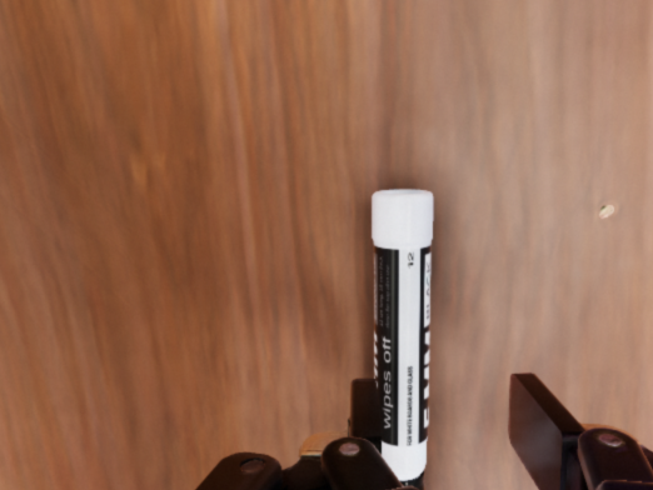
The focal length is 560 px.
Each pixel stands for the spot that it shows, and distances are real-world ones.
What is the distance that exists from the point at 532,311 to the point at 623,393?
0.147ft

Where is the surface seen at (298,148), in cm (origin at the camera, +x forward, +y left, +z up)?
(17.4, 0.9, 3.0)

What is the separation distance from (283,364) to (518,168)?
99 millimetres

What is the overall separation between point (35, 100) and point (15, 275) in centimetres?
5.6

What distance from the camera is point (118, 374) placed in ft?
0.619

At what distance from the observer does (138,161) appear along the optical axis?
0.175 metres

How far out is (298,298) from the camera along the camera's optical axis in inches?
7.21

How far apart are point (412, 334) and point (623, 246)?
0.076 m

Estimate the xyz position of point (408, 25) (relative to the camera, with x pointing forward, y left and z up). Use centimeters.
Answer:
(16.7, -2.4, 6.4)

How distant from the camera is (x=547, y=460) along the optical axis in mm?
134

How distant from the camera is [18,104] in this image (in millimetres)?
172

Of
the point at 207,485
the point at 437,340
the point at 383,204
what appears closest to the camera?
the point at 207,485

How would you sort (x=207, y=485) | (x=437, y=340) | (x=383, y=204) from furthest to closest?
(x=437, y=340) > (x=383, y=204) > (x=207, y=485)

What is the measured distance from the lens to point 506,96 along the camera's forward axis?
0.171 meters

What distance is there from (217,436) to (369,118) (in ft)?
0.390

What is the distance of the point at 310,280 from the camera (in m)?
0.182

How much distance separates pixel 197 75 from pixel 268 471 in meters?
0.116

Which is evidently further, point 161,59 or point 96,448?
point 96,448

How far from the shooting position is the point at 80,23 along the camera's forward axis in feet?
0.549

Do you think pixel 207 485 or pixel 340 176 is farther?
pixel 340 176

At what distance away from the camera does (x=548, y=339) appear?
186mm

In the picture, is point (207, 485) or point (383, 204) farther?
point (383, 204)

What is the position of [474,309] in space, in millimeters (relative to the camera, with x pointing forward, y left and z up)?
(184, -49, -21)
